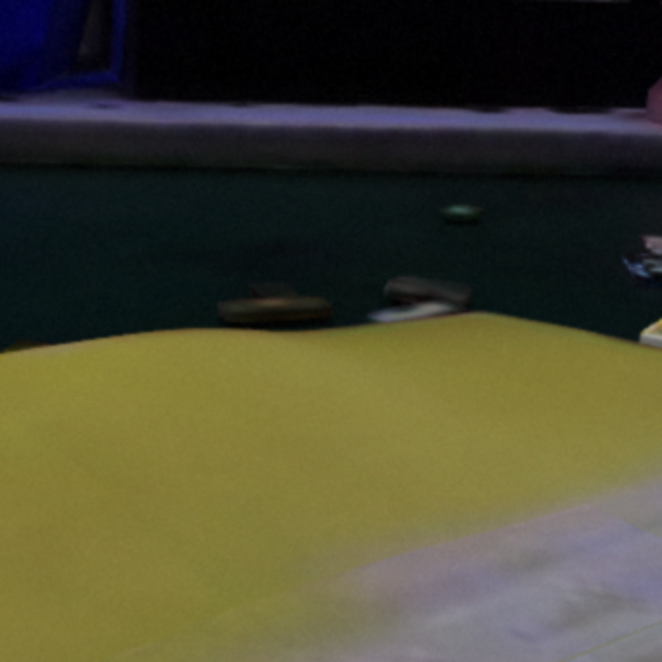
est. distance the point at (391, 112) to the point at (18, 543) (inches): 9.9
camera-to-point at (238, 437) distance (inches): 6.6
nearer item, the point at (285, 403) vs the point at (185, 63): point at (285, 403)
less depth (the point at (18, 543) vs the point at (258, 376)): point at (18, 543)
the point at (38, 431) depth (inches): 6.3
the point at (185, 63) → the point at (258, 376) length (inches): 8.1
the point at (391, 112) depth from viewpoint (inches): 14.9
